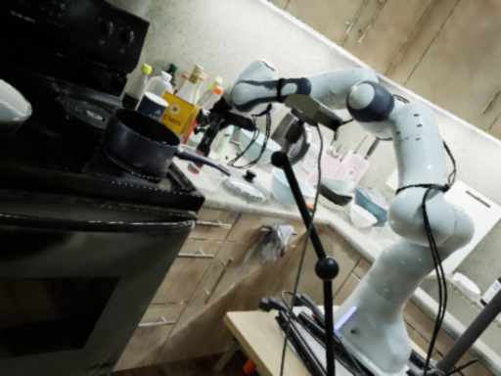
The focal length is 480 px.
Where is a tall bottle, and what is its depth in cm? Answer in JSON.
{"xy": [184, 94], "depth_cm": 165.7}
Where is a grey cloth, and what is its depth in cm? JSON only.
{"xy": [268, 252], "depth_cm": 174.5}
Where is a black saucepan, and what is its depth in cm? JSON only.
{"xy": [127, 142], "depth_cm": 116.1}
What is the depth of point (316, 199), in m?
0.786
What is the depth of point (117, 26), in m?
1.488
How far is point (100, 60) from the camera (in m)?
1.502
